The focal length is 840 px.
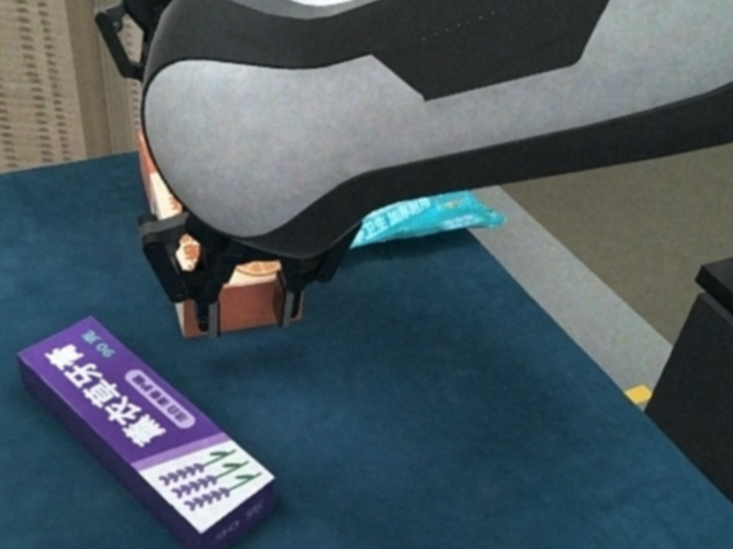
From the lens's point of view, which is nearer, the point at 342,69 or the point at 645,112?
the point at 645,112

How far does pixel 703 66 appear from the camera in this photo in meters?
0.19

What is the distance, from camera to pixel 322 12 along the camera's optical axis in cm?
24.6

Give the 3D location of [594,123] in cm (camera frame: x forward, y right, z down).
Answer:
(21.1, 5.8, -3.8)

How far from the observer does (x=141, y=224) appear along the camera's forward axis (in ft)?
1.64

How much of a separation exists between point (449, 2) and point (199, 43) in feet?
0.30

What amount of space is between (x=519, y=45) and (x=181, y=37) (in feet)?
0.39

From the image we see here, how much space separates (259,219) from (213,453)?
256mm

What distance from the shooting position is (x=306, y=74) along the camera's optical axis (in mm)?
250

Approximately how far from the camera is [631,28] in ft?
0.64

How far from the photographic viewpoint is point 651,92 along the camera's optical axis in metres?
0.20

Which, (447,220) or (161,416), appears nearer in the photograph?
(161,416)

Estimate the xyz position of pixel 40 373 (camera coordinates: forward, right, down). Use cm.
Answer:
(53.8, -20.4, 6.2)

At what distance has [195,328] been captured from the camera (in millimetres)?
617

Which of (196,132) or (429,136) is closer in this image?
(429,136)

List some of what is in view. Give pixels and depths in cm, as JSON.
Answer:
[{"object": "purple toothpaste box", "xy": [199, 500], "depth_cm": 47.8}]

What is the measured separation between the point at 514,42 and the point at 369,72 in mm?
46

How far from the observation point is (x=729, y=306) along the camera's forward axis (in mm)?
712
